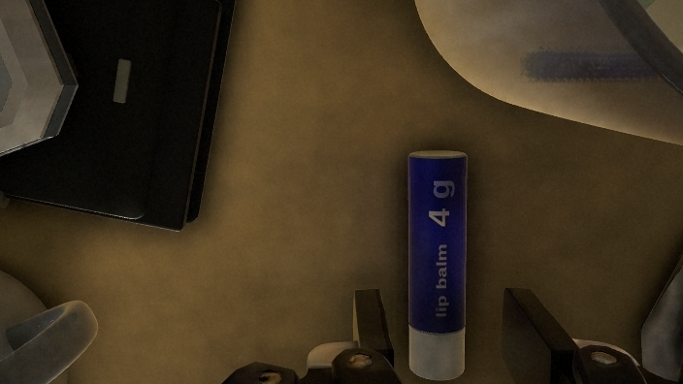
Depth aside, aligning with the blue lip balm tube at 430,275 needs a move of 2 millimetres left and 10 millimetres up.
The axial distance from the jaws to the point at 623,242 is 24 millimetres.
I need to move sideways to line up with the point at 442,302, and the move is 2 millimetres right.
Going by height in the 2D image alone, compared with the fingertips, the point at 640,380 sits lower.
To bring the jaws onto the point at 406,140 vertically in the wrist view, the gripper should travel 47 millimetres up.
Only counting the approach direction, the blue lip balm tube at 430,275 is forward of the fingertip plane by 7 millimetres.
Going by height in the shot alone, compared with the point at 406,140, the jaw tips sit lower.
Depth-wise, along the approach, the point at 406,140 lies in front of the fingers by 26 millimetres.
